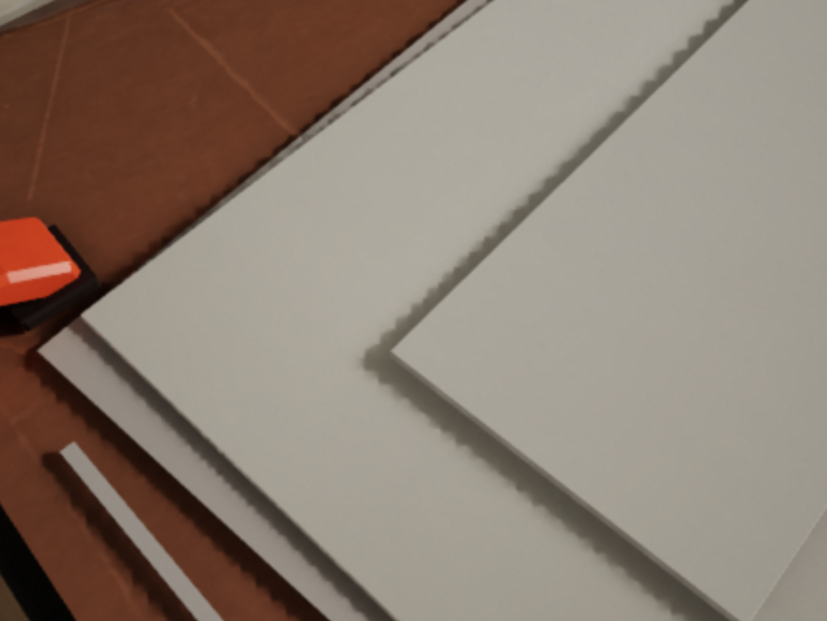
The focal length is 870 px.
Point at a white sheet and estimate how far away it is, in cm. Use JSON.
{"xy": [110, 372], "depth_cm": 22.7}
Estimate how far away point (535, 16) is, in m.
0.291
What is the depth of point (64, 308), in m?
0.238
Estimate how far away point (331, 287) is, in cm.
23.7
